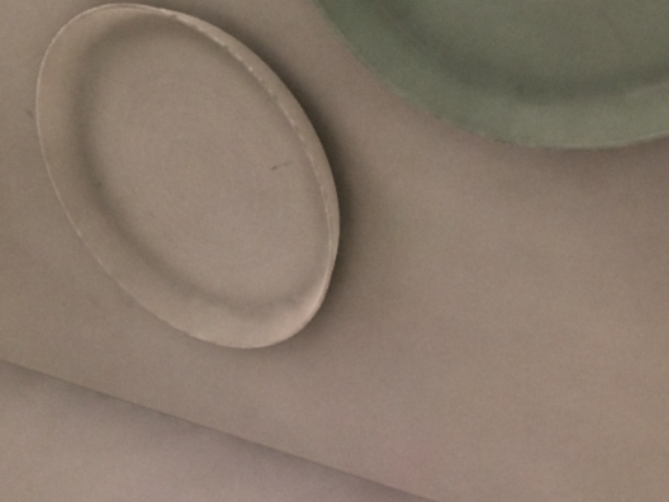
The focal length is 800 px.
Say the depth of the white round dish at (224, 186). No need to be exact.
40 centimeters

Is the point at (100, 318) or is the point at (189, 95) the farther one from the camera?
the point at (100, 318)

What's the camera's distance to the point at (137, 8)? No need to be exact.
35 centimeters

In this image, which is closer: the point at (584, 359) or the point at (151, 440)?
the point at (584, 359)

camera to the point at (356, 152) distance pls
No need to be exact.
35 centimeters

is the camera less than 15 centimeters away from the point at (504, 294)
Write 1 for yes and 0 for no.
0

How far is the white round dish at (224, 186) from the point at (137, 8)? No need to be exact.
10 centimeters

